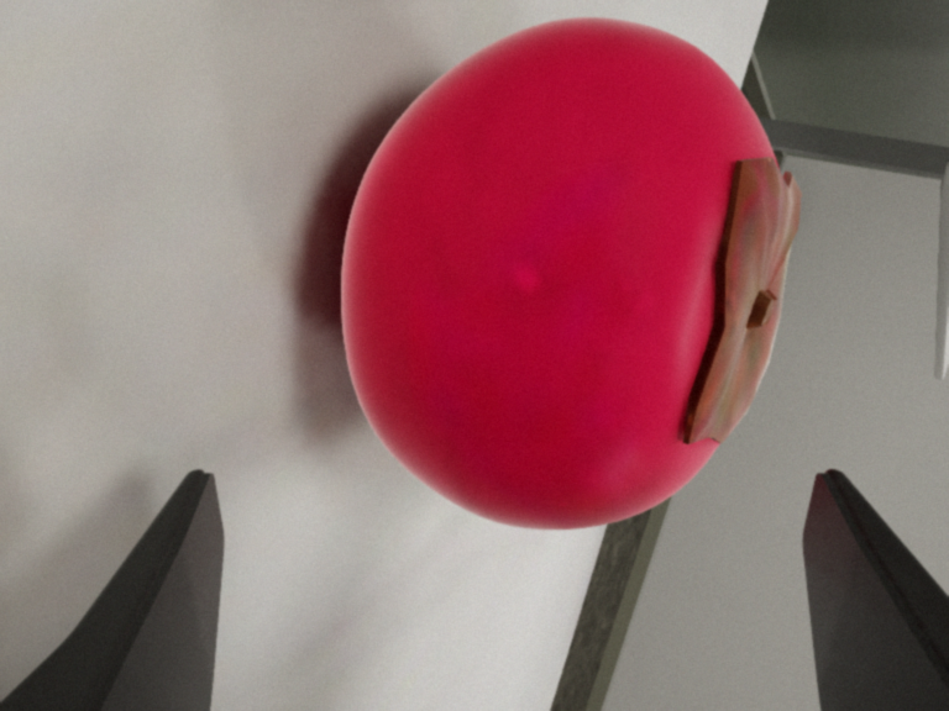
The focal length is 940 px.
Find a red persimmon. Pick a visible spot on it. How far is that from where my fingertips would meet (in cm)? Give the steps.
Where the fingertips would meet: at (515, 507), depth ≈ 11.9 cm
Red persimmon: at (497, 353), depth ≈ 12.0 cm
Ahead = object depth - fingertip depth = 12.0 - 11.9 = 0.1 cm
Right of the fingertips ≈ -0.2 cm
Down from the fingertips ≈ -1.9 cm
Total distance = sqrt(ahead^2 + right^2 + down^2) = sqrt(0.1^2 + (-0.2)^2 + (-1.9)^2) = 1.9 cm
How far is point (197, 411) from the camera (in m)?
0.138
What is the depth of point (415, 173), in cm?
12.5
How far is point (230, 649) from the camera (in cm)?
16.0
